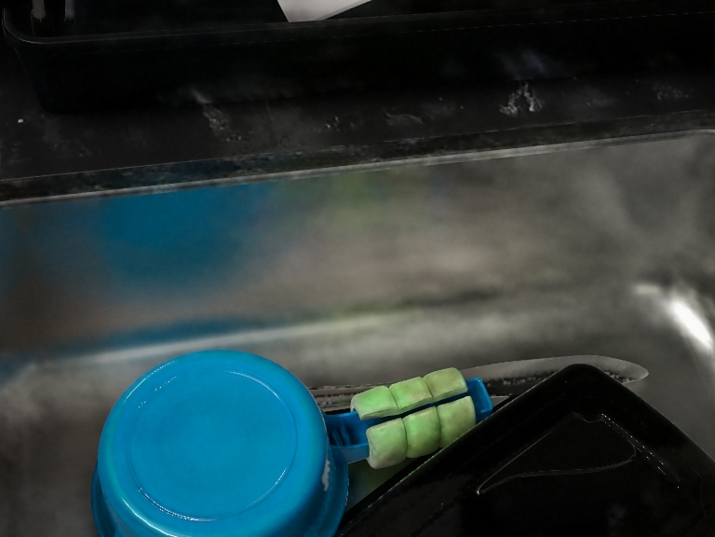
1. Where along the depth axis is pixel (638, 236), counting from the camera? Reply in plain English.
About 66.0 centimeters.
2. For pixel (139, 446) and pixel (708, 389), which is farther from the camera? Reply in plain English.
Pixel (708, 389) lies farther out.
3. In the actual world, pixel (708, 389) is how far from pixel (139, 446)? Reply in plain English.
About 29.6 centimeters.
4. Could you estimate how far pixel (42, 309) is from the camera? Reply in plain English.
About 60.6 centimeters from the camera.
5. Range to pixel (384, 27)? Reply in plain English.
54.2 centimeters or so.
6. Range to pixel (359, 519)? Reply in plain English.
Around 54.3 centimeters.
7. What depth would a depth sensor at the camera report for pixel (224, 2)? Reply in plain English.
It's roughly 59.6 centimeters from the lens.
